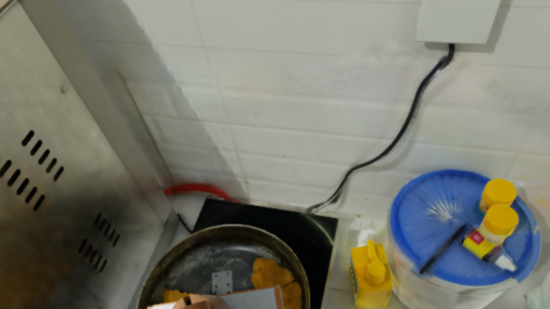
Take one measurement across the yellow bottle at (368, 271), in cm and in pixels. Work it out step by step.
Physical size ≈ 14.5 cm
Opposite edges: (361, 232), (376, 307)
Size in the image = √((376 - 361)² + (307 - 232)²) = 76 px
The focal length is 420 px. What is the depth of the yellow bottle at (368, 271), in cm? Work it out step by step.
Distance from the camera = focal length · physical size / size in the image = 420 · 14.5 / 76 = 80.1 cm
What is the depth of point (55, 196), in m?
0.574
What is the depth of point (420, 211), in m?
0.698
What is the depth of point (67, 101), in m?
0.573
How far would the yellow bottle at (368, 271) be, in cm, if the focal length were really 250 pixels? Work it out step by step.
Distance from the camera = focal length · physical size / size in the image = 250 · 14.5 / 76 = 47.7 cm
